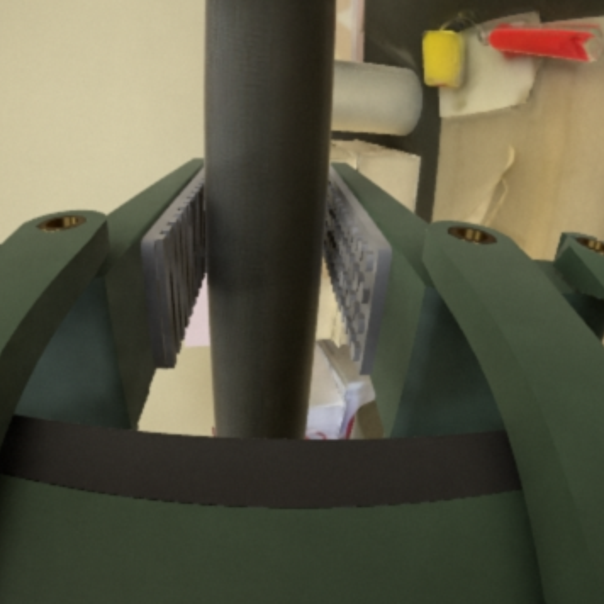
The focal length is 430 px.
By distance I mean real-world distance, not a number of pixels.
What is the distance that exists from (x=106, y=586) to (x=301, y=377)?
0.085 m

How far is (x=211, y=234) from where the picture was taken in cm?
8.4

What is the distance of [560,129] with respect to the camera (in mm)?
276

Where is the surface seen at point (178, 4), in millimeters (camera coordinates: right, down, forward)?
(-511, -1291, 1518)

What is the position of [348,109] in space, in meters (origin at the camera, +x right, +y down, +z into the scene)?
(0.054, -0.209, 0.440)

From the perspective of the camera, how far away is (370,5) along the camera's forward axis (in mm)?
527

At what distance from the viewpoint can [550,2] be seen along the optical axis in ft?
0.815

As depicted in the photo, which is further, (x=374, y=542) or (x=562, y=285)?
(x=562, y=285)

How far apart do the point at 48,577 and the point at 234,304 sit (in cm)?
7.3

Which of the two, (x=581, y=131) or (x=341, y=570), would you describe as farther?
(x=581, y=131)

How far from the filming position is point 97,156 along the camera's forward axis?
5.598 ft

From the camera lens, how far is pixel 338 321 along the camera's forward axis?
0.554 metres

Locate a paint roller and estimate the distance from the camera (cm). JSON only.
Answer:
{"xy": [438, 70], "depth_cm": 35.6}

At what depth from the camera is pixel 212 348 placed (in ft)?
0.320

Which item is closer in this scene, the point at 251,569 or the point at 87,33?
the point at 251,569

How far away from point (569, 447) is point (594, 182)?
0.321m

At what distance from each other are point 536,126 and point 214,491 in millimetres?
373

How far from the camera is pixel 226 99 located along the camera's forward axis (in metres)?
0.069
